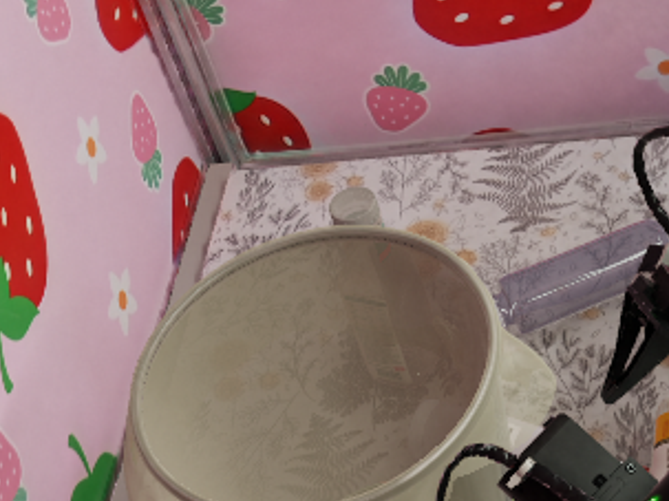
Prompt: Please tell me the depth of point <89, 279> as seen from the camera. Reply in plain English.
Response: The distance from the camera to point <89, 279> is 1.58 m.

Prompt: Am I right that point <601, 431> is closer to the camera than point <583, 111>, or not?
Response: yep

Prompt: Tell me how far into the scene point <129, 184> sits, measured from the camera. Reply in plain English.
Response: Point <129, 184> lies at roughly 1.68 m from the camera.

